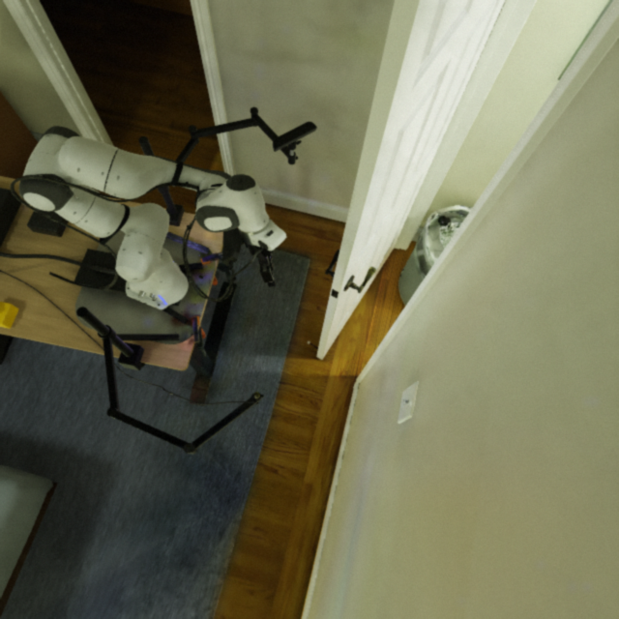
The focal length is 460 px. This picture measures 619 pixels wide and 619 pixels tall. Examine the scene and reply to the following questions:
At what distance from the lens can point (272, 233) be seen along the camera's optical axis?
1211mm

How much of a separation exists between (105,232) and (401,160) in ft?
2.715

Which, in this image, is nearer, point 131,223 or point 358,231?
point 358,231

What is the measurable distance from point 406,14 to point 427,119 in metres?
0.614

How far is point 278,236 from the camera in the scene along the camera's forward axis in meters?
1.208

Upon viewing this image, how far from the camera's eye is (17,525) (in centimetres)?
173.5

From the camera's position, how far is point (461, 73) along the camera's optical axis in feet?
4.352

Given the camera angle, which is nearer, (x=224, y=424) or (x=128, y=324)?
(x=224, y=424)

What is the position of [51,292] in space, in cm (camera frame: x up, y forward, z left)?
(6.4, 172.5, 96.7)

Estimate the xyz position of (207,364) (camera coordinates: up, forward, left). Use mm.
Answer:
(-264, 2218, 492)

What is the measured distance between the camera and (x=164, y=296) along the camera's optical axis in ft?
5.306

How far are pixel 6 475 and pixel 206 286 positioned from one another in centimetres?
102.8

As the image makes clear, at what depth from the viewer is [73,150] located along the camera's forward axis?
1028 mm

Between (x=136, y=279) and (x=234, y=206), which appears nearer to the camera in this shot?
(x=234, y=206)

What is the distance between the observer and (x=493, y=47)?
145.5cm

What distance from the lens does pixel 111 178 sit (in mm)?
1059

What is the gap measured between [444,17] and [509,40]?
81.5 centimetres
